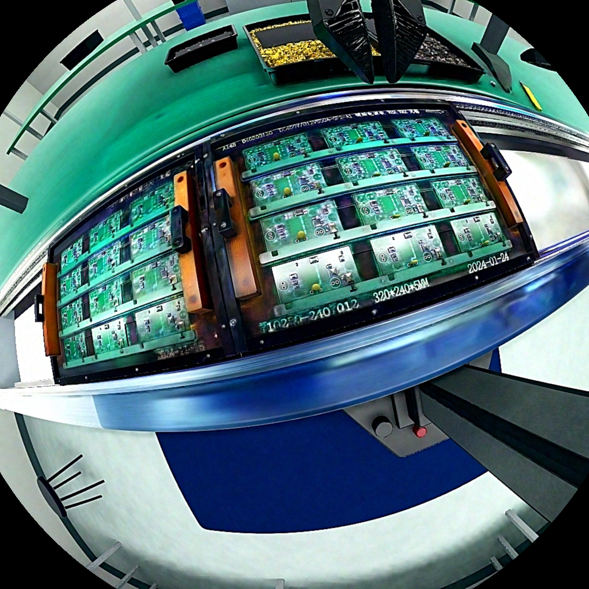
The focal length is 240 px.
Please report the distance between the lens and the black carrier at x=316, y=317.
185 millimetres
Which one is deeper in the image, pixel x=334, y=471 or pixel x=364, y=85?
pixel x=334, y=471
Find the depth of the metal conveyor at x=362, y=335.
172 millimetres
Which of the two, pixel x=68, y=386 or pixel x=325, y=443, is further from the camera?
pixel x=325, y=443
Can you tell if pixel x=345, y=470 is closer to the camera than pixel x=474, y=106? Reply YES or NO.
NO
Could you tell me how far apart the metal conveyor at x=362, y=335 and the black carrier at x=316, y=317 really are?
38 millimetres
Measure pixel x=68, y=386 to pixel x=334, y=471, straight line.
1012 millimetres
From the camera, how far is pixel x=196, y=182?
216 millimetres
